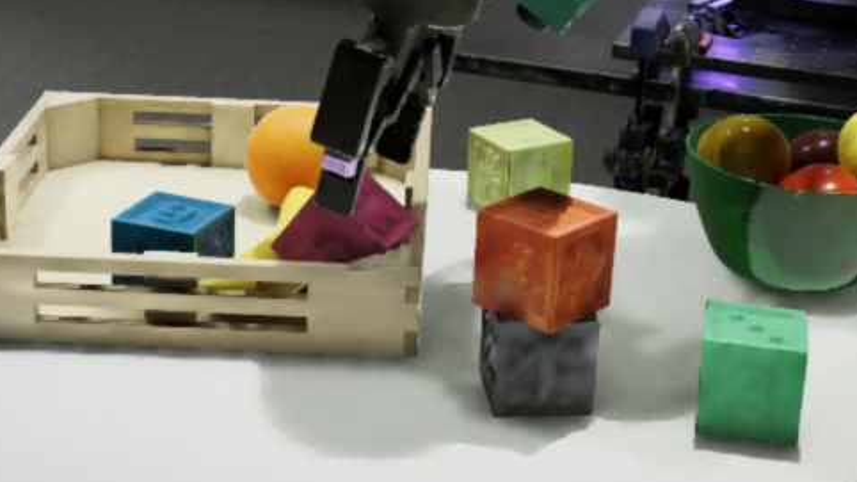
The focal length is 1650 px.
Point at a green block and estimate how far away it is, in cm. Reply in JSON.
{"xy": [770, 354], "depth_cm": 83.8}
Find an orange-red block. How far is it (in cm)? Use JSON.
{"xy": [544, 285], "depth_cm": 83.8}
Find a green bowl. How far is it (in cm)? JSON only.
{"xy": [758, 248], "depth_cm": 101.0}
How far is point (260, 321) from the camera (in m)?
0.95
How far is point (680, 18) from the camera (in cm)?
143.6
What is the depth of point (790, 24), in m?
1.44
